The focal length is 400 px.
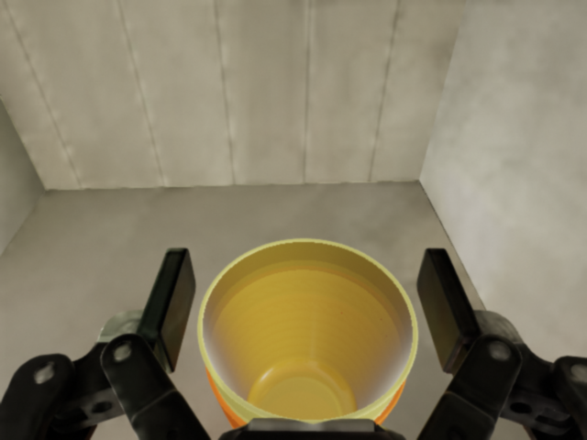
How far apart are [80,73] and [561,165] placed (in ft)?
1.047

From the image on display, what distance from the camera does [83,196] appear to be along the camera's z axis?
0.355 metres

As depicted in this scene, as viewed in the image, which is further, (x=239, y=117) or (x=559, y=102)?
(x=239, y=117)

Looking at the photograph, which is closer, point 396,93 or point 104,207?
point 396,93

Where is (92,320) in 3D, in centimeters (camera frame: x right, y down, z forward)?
(-13.0, 6.5, 25.7)

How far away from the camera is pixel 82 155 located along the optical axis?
0.341 meters

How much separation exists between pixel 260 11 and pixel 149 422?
26.9 cm

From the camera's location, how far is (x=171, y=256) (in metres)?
0.137

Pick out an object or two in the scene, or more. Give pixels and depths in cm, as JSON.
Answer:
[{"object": "yellow cup", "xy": [259, 324], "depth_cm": 18.6}]

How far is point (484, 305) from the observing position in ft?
0.884

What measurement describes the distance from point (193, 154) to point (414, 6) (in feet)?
0.681

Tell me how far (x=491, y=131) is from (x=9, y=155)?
0.355 meters

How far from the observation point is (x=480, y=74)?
266 millimetres

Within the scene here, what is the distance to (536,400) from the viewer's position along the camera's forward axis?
0.102 meters

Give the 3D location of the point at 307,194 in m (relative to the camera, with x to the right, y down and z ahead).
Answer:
(0.013, -0.023, 0.362)

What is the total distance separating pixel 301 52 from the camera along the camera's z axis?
0.974ft

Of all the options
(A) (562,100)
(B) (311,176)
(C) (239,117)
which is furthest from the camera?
(B) (311,176)

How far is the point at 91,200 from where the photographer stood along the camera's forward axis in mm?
351
